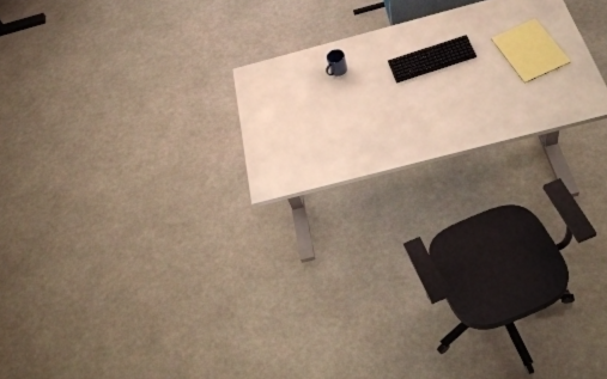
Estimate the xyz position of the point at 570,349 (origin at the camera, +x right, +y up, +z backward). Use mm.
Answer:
(1146, -689, -3142)

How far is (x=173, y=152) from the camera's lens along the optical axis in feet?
13.625

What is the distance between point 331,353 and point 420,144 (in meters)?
1.073

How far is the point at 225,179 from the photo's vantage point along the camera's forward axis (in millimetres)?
3978

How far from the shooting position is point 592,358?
10.191 ft

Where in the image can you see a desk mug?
[335, 66]

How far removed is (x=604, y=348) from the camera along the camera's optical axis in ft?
10.222

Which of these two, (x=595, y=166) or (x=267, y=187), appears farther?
(x=595, y=166)

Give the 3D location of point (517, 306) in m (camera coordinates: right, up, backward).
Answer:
(0.819, -0.448, -2.796)

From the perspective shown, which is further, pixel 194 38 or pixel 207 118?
pixel 194 38

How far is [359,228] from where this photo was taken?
365.3cm

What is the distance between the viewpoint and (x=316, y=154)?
3056 mm

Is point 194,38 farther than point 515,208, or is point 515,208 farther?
point 194,38

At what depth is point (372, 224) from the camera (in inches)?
143.73

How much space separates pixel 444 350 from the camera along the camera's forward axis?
10.604ft

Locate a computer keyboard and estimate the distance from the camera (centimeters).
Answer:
[437, 53], 316.6 centimeters

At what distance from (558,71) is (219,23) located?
2306 millimetres

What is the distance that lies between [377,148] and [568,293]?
41.62 inches

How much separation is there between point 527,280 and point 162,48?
9.103 ft
